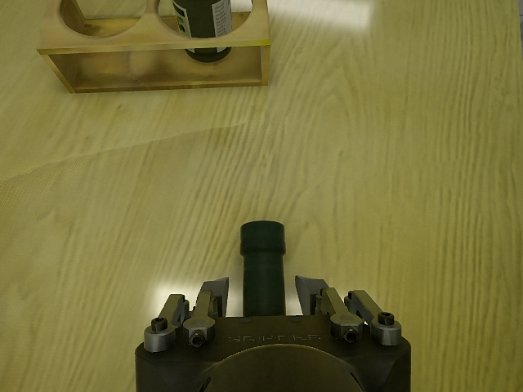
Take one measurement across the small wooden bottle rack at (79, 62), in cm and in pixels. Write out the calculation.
Actual size ≈ 17.9 cm
Opposite edges: (36, 46), (270, 46)
Size in the image = 270 − 36 = 234 px
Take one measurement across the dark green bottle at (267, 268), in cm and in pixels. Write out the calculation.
Actual size ≈ 2.7 cm
Opposite edges: (242, 268), (283, 268)
Size in the image = 283 − 242 = 41 px
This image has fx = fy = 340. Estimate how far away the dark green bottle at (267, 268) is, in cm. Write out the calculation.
Distance from the camera = focal length × actual size / size in the image = 340 × 2.7 / 41 = 22.4 cm
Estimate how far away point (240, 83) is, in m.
0.310
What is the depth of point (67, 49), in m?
0.260
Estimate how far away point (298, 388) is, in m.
0.070
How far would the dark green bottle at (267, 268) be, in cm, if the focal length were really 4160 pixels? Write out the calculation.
Distance from the camera = focal length × actual size / size in the image = 4160 × 2.7 / 41 = 274.0 cm
